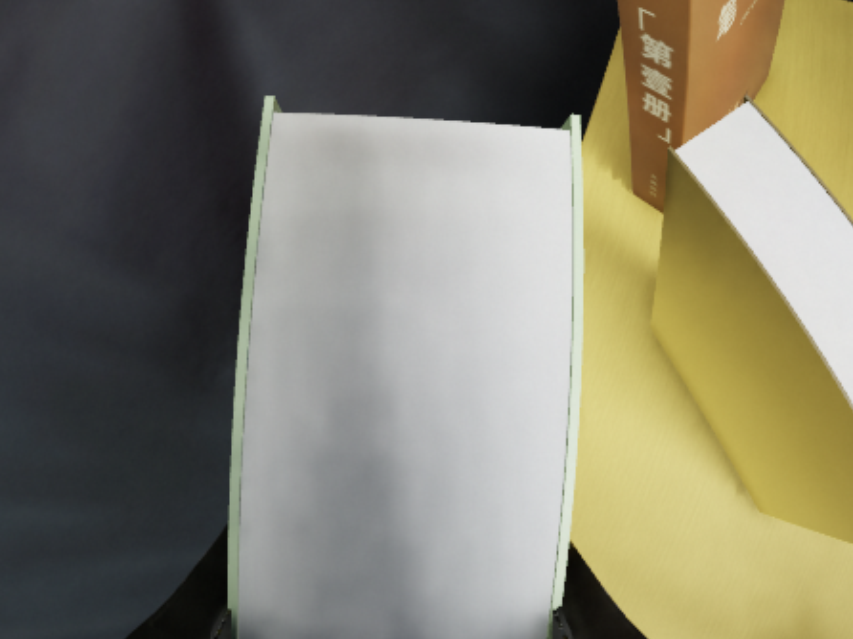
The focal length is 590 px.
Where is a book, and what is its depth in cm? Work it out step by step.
Position in the image: (433, 347)
Edge pixels: (233, 398), (579, 418)
Size in the image = √((579 − 233)² + (418 − 398)²) = 347 px
True size ≈ 4.1 cm
Depth = focal length × true size / size in the image = 590 × 4.1 / 347 = 7.0 cm
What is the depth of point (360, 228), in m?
0.071
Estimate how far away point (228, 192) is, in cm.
91.0
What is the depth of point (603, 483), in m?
0.379
